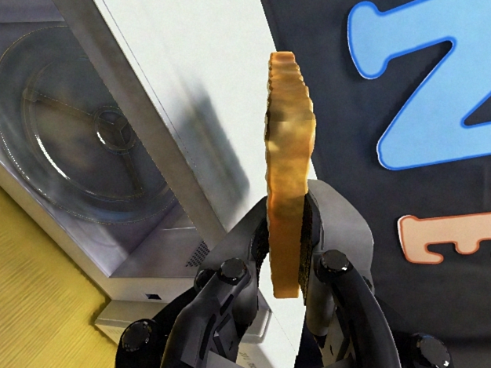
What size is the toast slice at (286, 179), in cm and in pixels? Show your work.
Real span ≈ 12.6 cm
Endpoints: (280, 298), (293, 54)
Span in pixels = sqrt((293 - 280)^2 + (298 - 54)^2) = 244 px
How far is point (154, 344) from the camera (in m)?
0.073
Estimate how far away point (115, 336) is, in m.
0.320
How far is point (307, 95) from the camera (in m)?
0.085
